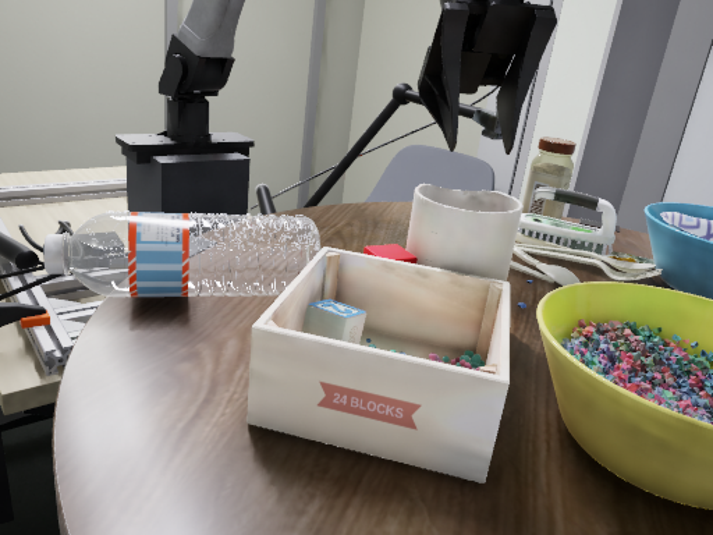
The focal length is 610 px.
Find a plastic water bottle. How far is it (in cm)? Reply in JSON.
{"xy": [226, 258], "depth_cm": 44.2}
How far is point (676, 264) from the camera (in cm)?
58.1
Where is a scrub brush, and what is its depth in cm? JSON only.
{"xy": [557, 229], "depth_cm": 66.2}
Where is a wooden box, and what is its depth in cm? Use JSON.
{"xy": [394, 417], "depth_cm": 30.9}
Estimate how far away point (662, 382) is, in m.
0.38
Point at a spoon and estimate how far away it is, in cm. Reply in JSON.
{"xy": [554, 272], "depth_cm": 58.3}
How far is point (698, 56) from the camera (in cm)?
191.6
